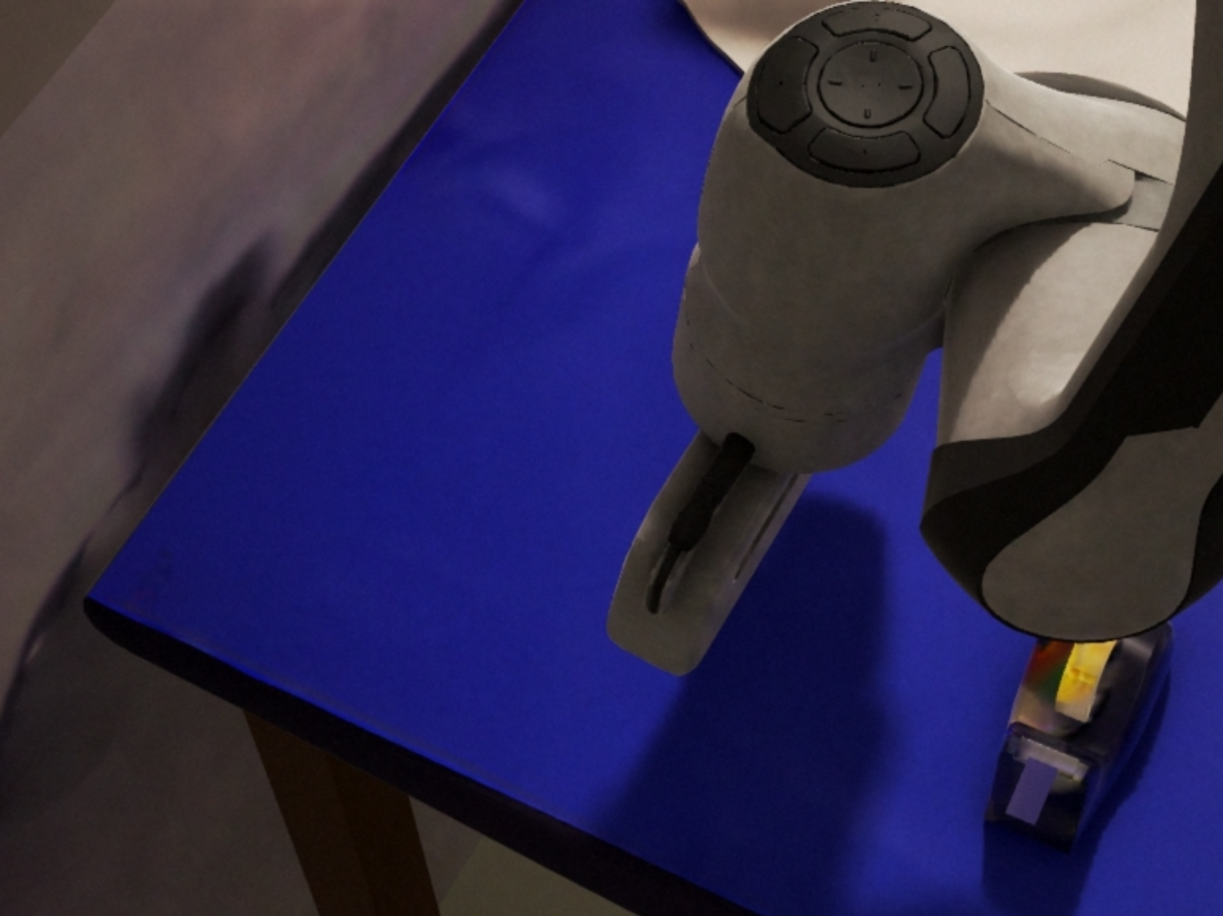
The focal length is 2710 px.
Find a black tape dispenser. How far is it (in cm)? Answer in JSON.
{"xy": [1056, 762], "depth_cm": 102.2}
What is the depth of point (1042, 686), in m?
1.058
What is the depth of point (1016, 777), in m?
1.033
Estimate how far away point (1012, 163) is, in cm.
83.0
